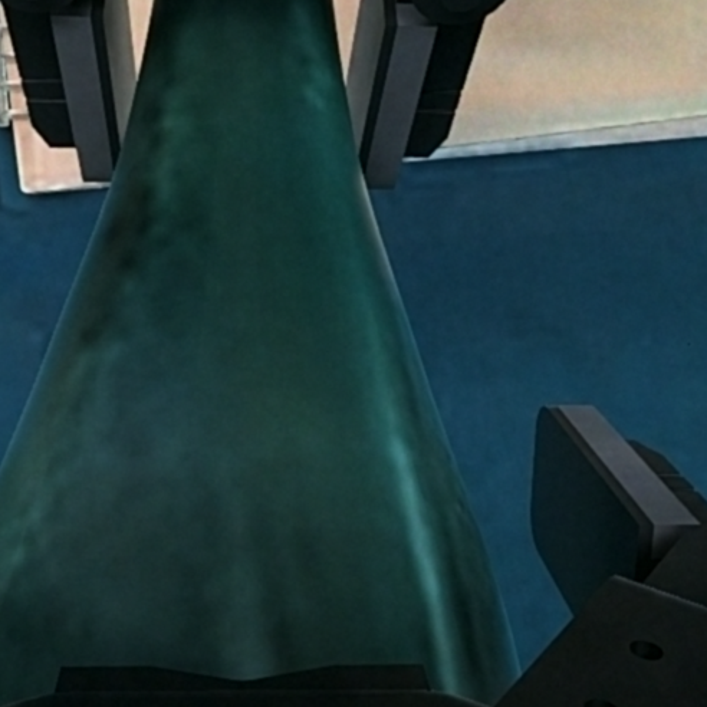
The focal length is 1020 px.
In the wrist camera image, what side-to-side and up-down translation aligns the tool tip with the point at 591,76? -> 11.9 centimetres right, 4.3 centimetres up.
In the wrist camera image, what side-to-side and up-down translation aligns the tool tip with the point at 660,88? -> 14.2 centimetres right, 3.9 centimetres up.
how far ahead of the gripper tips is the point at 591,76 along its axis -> 20.0 centimetres.
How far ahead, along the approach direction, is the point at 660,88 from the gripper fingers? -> 19.9 centimetres.
